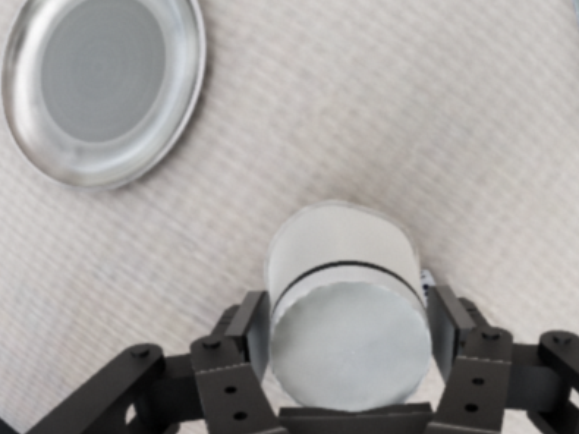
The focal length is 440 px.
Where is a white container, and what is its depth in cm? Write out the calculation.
Position in the image: (380, 354)
Endpoints: (271, 309), (423, 301)
Apparent size = √((423 − 271)² + (309 − 301)²) = 152 px
Real size ≈ 4.7 cm
Distance = focal length × real size / apparent size = 440 × 4.7 / 152 = 13.6 cm
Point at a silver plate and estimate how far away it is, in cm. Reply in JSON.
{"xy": [115, 112], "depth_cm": 21.4}
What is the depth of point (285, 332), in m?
0.13
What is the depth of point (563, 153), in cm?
22.7
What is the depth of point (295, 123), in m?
0.22
